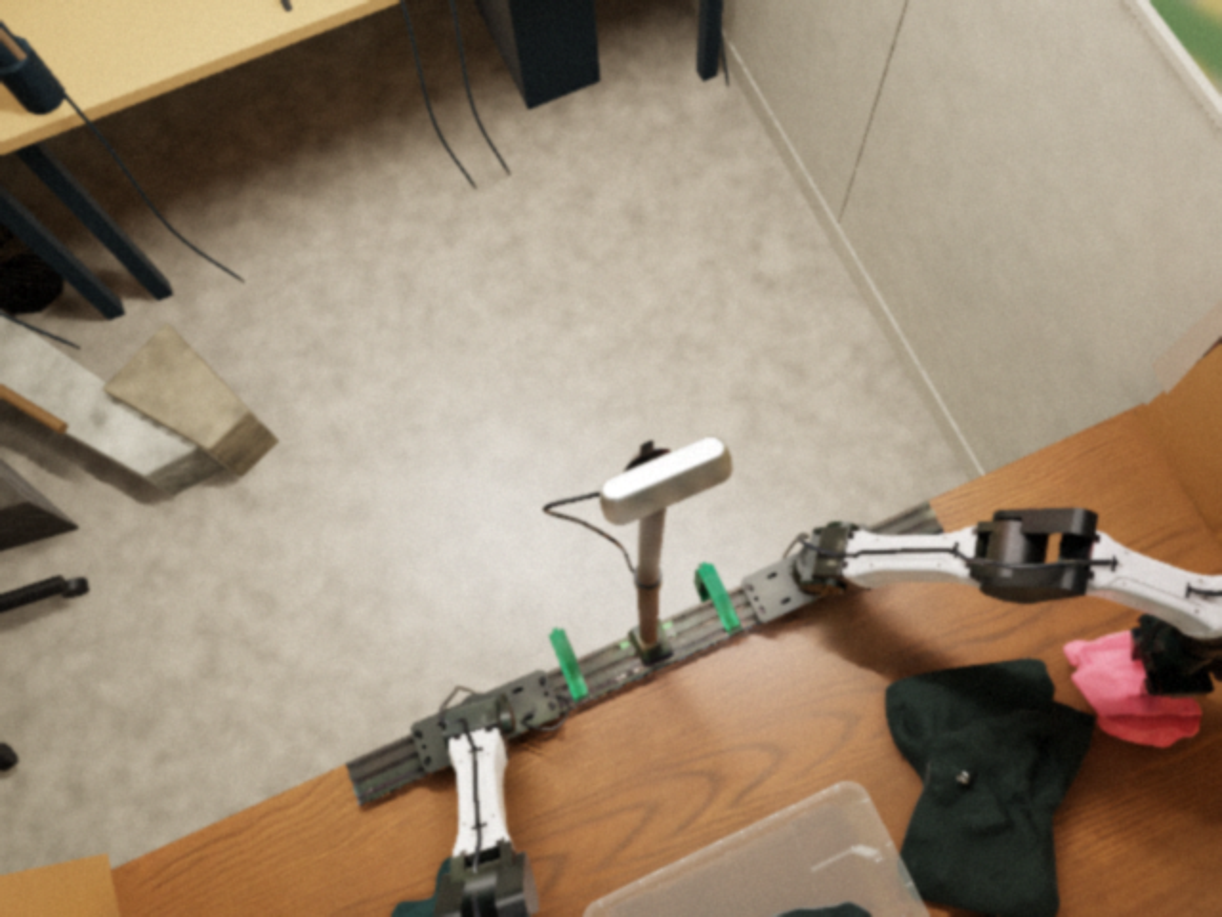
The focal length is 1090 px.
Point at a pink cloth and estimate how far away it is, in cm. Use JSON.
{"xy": [1140, 719], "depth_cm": 141.4}
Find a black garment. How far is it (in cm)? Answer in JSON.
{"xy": [1022, 740], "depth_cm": 143.3}
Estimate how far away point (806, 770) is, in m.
1.492
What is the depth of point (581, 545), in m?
2.365
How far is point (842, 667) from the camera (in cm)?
153.4
